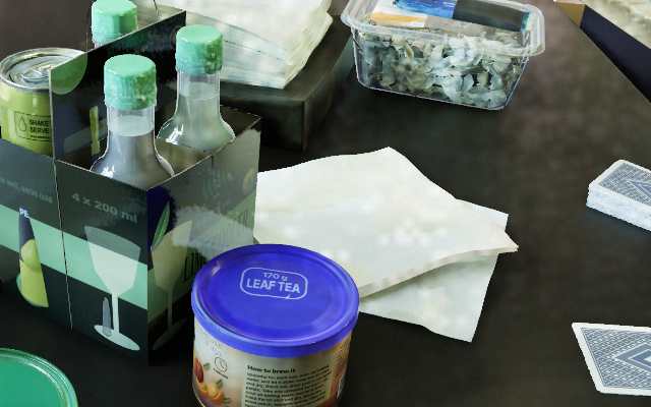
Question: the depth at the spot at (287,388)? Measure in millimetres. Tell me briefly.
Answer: 447 millimeters from the camera.

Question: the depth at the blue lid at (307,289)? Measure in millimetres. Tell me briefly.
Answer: 471 millimeters from the camera.

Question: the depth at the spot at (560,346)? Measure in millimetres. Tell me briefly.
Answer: 551 millimeters from the camera.

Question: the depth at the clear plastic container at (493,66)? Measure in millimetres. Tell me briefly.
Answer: 800 millimeters from the camera.

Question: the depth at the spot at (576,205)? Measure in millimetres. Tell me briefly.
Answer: 701 millimeters from the camera.

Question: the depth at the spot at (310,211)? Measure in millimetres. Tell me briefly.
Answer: 632 millimeters from the camera.

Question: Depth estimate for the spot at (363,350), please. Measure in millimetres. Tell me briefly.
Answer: 529 millimeters, roughly.

